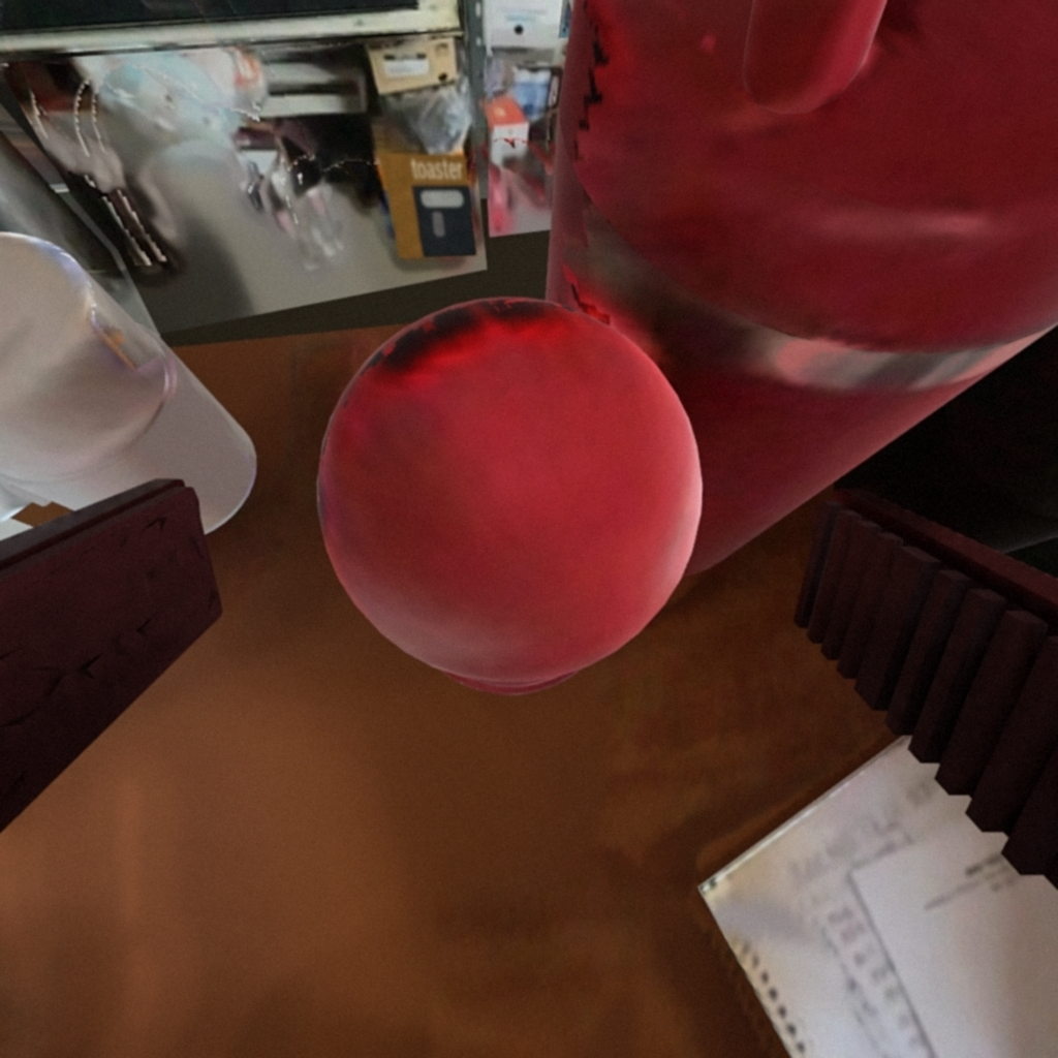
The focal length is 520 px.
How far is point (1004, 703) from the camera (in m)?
0.05
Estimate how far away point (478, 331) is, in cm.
7.7
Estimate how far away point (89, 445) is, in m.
0.17
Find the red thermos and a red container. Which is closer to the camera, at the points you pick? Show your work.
Red thermos: at (779, 403), depth ≈ 11.1 cm
Red container: at (559, 491), depth ≈ 7.0 cm
Depths: 7.0 < 11.1
Closer: red container
